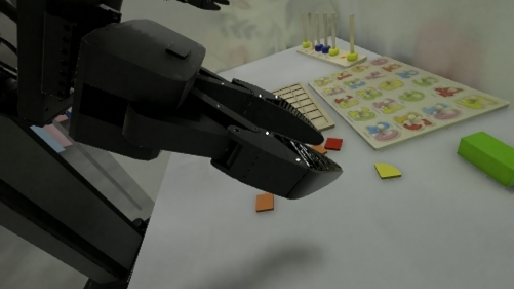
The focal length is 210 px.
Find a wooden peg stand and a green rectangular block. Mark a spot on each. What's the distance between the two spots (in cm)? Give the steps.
Wooden peg stand: at (309, 52), depth ≈ 77.4 cm
Green rectangular block: at (478, 148), depth ≈ 26.5 cm
Gap in the image plane ≈ 29.4 cm
Depth gap = 77.4 - 26.5 = 50.9 cm
Straight-line distance = sqrt(gap in the image plane^2 + depth gap^2) = sqrt(29.4^2 + 50.9^2) = 58.8 cm
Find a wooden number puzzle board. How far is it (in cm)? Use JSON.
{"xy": [386, 94], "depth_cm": 42.8}
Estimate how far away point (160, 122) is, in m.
0.10
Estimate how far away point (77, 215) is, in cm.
57.0
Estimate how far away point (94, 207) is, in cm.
62.2
